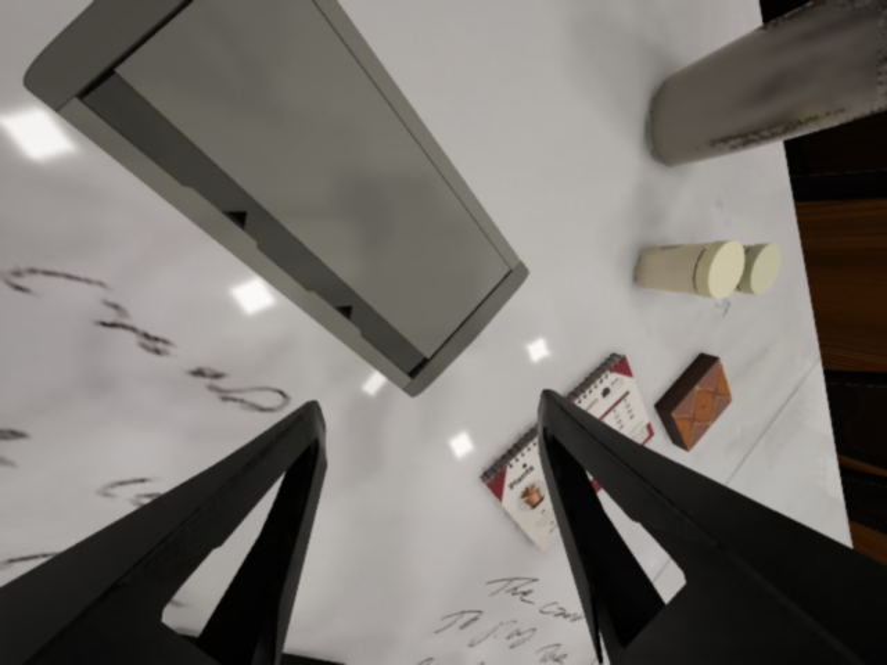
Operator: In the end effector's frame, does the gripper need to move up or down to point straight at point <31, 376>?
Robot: Down.
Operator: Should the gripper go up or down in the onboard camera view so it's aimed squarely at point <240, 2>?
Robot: Up.
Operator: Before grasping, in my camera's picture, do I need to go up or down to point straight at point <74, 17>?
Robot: Up.
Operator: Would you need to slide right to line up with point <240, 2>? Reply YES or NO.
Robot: NO.
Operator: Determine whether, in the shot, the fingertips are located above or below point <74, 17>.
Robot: Below.
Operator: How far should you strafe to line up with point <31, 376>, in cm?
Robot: 22.2 centimetres left.
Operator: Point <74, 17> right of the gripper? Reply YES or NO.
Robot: NO.
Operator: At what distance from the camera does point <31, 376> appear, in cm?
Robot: About 16.5 centimetres.
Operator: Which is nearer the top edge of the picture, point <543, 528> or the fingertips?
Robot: The fingertips.
